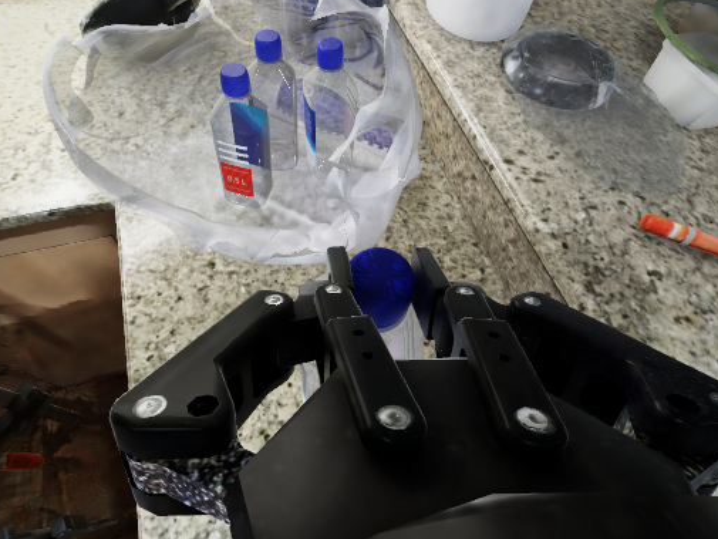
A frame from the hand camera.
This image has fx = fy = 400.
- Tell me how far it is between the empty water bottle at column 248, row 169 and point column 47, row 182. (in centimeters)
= 30.9
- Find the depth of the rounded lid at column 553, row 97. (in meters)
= 0.505
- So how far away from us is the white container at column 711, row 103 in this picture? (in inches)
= 20.3
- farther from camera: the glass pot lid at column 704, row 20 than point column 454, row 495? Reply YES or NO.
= YES
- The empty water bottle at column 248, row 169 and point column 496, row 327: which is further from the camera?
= empty water bottle at column 248, row 169
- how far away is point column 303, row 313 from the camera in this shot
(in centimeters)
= 11.9
